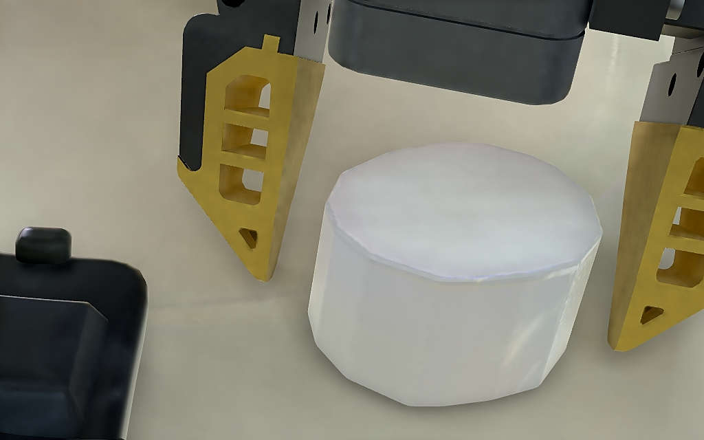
the depth at pixel 515,322 in inches? Answer in JSON.
Answer: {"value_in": 9.2}
Quick one: depth of pixel 315,299 in inches? Answer in JSON.
Answer: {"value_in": 10.2}
I want to know how far pixel 2,367 is from the camera. Answer in inches. Answer in JSON.
Answer: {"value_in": 8.0}
Tell me if pixel 262,24 is beyond 20in from the camera. Answer in JSON.
Answer: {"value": false}
How far from the camera would you say pixel 485,305 is in inches? Answer in JSON.
Answer: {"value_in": 9.0}
